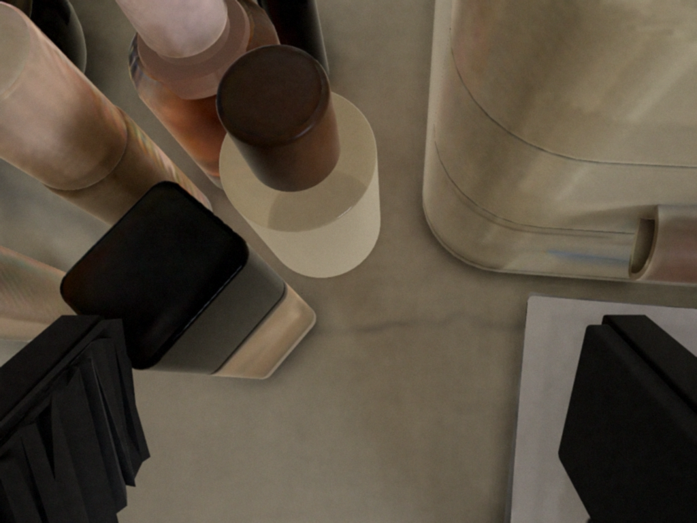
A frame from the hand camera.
Q1. Quick one: depth of pixel [160, 250] in cm? Reply in plain English.
A1. Roughly 11.0 centimeters from the viewpoint.

Q2. What's farther from the viewpoint: pixel [689, 101] or pixel [207, 99]? Reply in plain English.
A2. I think pixel [207, 99].

Q3. How far does pixel [666, 338] lie from the point of view of this shot in cm? Reply in plain English.
A3. Close to 6.8 centimeters.

Q4. As seen in the photo, which lies farther from the camera: pixel [103, 407] or pixel [39, 274]? Reply in plain English.
A4. Pixel [39, 274] is more distant.

Q5. Give me the depth of pixel [445, 154]. Give it in cm. Reply in plain English.
A5. The depth is 15.2 centimeters.

